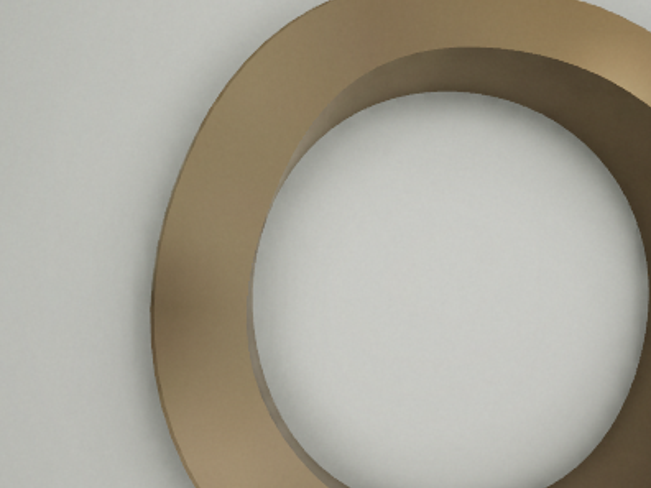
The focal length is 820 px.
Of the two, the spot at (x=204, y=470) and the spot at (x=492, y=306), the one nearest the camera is the spot at (x=204, y=470).
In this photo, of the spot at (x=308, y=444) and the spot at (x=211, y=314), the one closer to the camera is the spot at (x=211, y=314).
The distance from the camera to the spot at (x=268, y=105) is 12.1 centimeters.
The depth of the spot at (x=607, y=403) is 14.4 centimeters.
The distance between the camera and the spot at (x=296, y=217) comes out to 14.4 centimeters.
